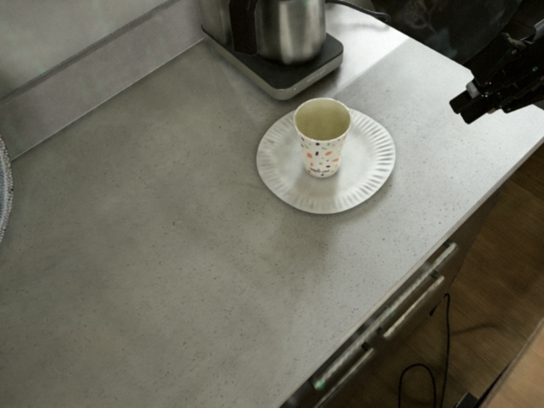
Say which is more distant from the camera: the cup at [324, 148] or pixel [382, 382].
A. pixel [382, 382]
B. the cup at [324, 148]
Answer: A
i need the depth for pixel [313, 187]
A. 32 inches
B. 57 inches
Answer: A
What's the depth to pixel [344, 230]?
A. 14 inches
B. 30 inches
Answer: B
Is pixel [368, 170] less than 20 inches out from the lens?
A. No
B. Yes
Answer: A
